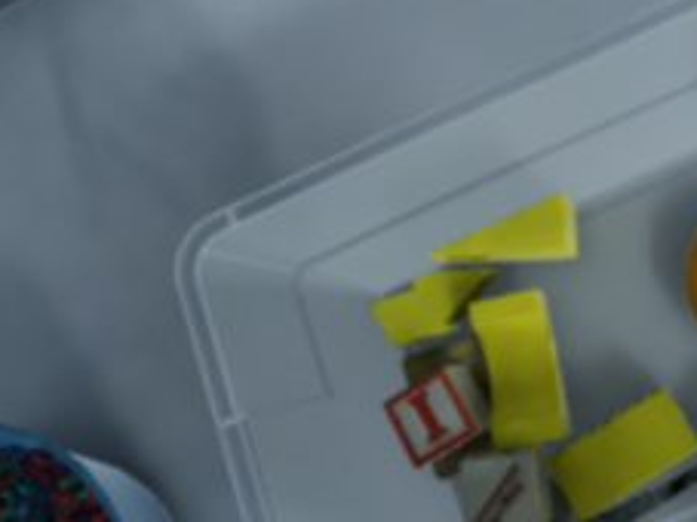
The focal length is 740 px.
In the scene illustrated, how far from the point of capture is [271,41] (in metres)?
0.42

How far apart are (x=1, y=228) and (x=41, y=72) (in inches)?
3.51

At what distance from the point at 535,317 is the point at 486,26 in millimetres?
156

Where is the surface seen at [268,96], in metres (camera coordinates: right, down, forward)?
(-0.036, -0.088, 0.418)

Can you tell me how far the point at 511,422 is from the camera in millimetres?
306

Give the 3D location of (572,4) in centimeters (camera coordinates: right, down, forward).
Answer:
(11.1, -12.8, 34.9)

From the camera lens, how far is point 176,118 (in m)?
0.44

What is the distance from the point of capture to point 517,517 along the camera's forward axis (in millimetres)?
294

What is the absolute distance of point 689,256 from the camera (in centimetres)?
29.9

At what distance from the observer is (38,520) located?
38.4cm

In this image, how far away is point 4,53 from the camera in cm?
49.5

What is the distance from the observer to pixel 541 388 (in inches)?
12.32

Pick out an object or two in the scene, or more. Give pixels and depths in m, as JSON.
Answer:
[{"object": "wooden toy block", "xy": [498, 508], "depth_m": 0.298}]
